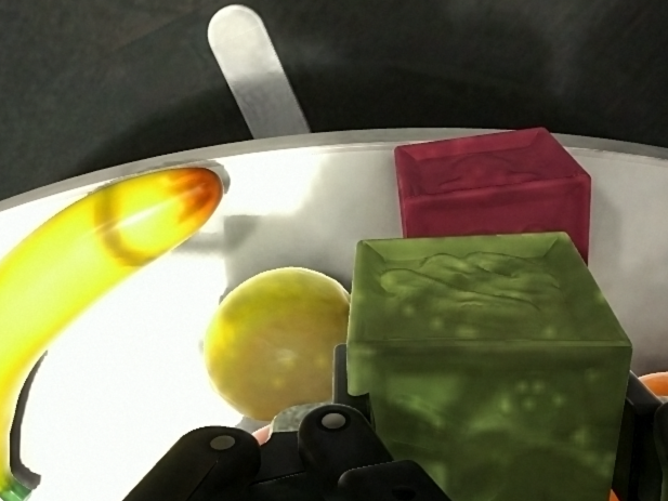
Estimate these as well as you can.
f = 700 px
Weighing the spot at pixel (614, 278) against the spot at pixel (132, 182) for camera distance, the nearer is the spot at pixel (132, 182).
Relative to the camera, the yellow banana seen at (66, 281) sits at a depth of 9.2 inches.
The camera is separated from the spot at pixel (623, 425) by 5.3 inches.
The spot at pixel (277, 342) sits 9.0 inches from the camera.
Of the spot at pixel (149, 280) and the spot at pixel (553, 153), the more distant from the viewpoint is the spot at pixel (149, 280).
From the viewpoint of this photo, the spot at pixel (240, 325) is 9.2 inches away.
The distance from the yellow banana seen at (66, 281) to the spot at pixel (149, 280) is 1.8 inches.
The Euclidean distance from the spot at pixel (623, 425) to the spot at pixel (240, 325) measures 5.2 inches.
